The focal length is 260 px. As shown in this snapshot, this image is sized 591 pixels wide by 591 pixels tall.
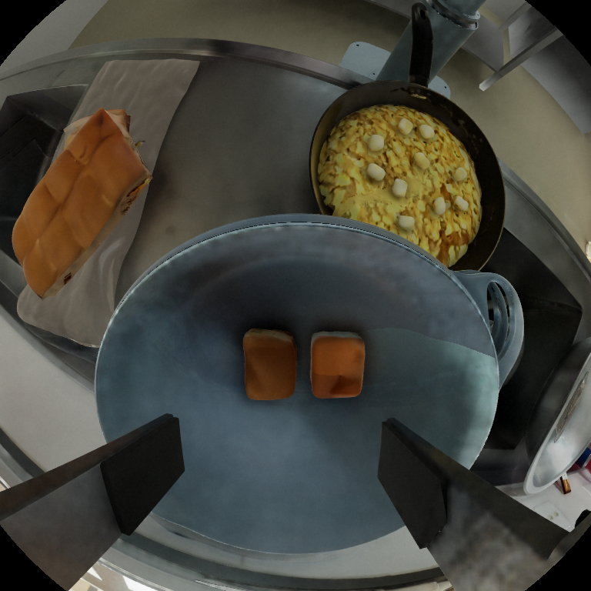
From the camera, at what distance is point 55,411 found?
22.3cm

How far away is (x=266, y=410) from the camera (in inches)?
13.36

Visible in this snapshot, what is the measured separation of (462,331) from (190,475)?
11.85 inches

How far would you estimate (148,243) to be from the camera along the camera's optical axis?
329 millimetres

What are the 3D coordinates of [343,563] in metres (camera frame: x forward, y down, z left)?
(0.191, 0.334, -0.060)

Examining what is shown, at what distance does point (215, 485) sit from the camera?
0.754 ft

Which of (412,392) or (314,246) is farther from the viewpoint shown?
(412,392)

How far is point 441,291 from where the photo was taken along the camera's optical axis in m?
0.152

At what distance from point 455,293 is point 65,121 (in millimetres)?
1178

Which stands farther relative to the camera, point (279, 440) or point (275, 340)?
point (279, 440)

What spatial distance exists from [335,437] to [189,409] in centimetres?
19.7

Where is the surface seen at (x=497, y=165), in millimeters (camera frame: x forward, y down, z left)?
(244, -177, -276)

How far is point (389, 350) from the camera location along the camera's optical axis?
0.963 ft

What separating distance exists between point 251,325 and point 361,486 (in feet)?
0.806

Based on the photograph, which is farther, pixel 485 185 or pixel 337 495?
pixel 485 185

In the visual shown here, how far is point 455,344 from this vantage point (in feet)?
0.603

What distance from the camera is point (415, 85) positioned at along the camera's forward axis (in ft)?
0.744
